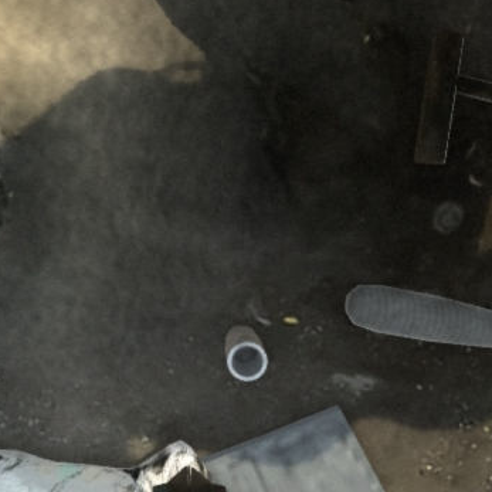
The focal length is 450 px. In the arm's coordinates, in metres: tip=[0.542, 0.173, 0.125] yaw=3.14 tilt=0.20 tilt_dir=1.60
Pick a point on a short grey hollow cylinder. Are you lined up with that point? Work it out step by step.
Short grey hollow cylinder: at (250, 363)
Going straight down, the gripper lands at: (186, 339)
Gap right in the picture: about 0.045 m
Gap up in the picture: about -0.010 m
Picture right, in the arm's axes = (cos(yaw), sin(yaw)) = (cos(3.14), sin(3.14)) = (-1.000, 0.002)
Picture up, in the arm's axes = (-sin(yaw), cos(yaw)) = (-0.002, -1.000)
Move = gap right * picture right + gap up * picture up = 0.045 * (-1.000, 0.002) + (-0.010) * (-0.002, -1.000) = (-0.045, 0.010) m
New position = tip + move = (0.542, 0.173) + (-0.045, 0.010) = (0.497, 0.183) m
Distance to move = sqrt((-0.045)^2 + 0.010^2) = 0.046 m
Lined up (within 0.02 m)? 0.046 >= 0.02, so no
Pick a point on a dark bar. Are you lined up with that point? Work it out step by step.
Dark bar: at (440, 81)
Going straight down, the gripper lands at: (186, 339)
Gap right in the picture: about 0.169 m
Gap up in the picture: about 0.186 m
Picture right, in the arm's axes = (cos(yaw), sin(yaw)) = (cos(3.14), sin(3.14)) = (-1.000, 0.002)
Picture up, in the arm's axes = (-sin(yaw), cos(yaw)) = (-0.002, -1.000)
Move = gap right * picture right + gap up * picture up = 0.169 * (-1.000, 0.002) + 0.186 * (-0.002, -1.000) = (-0.169, -0.186) m
New position = tip + move = (0.542, 0.173) + (-0.169, -0.186) = (0.373, -0.013) m
Distance to move = sqrt((-0.169)^2 + (-0.186)^2) = 0.251 m
Lined up (within 0.02 m)? 0.251 >= 0.02, so no
